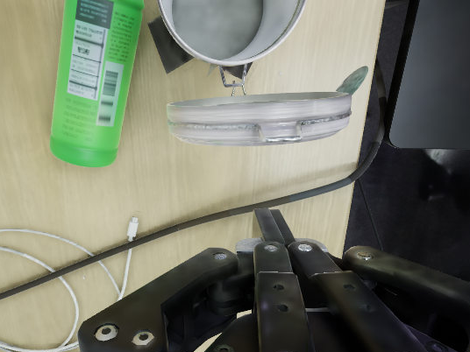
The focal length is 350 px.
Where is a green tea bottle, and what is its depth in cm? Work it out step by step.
Location: (113, 44)
Endpoints: (57, 77), (129, 85)
Apparent span = sqrt((129 - 57)^2 + (85 - 77)^2) = 72 px
Actual span ≈ 6.4 cm
Depth = focal length * actual span / apparent span = 350 * 6.4 / 72 = 31.1 cm
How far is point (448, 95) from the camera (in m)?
0.386
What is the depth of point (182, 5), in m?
0.336
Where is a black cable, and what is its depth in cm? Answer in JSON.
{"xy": [218, 216], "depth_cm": 40.5}
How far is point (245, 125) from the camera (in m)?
0.146
